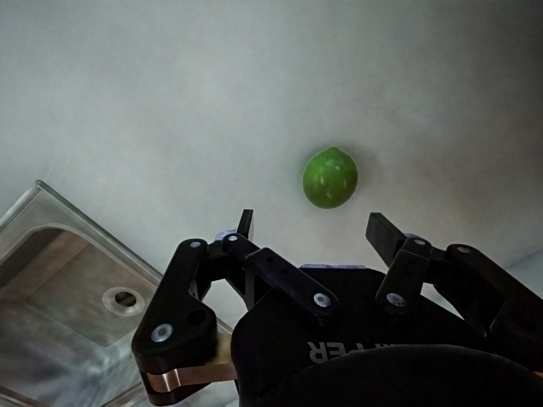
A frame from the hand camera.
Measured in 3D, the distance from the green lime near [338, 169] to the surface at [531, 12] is 23.2 centimetres.
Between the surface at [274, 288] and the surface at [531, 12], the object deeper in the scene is the surface at [531, 12].
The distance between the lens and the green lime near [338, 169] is 20.1 centimetres.
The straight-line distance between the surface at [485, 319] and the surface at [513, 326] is 3.1 centimetres.
